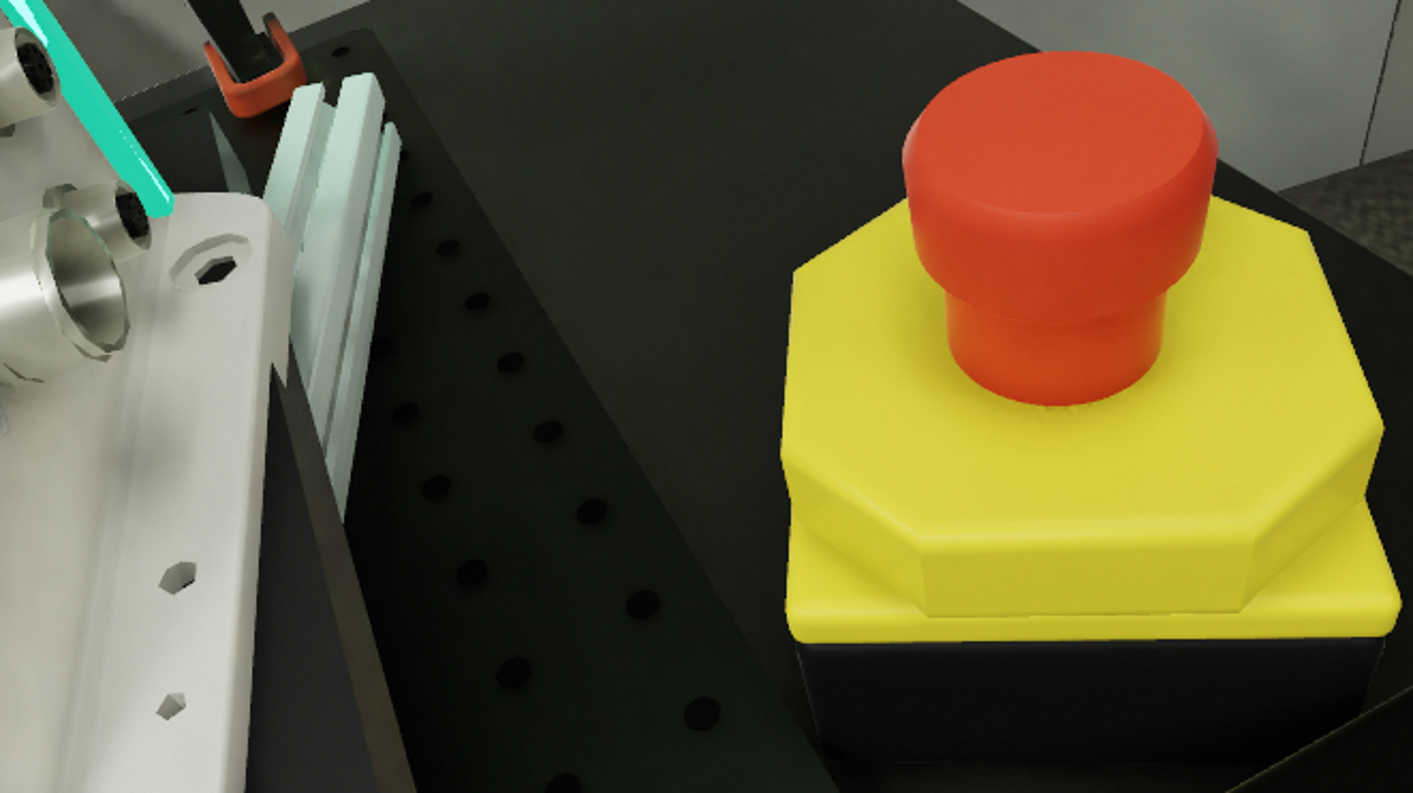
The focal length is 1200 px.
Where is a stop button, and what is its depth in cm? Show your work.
Pixel: (1022, 571)
Opposite edges: (784, 408), (1376, 408)
Span in pixels = 1376 - 784 = 592 px
Actual span ≈ 7.7 cm
Depth = focal length * actual span / span in pixels = 1200 * 7.7 / 592 = 15.6 cm
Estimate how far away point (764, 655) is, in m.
0.22
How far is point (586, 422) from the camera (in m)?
0.25
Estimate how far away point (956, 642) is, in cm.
17.0
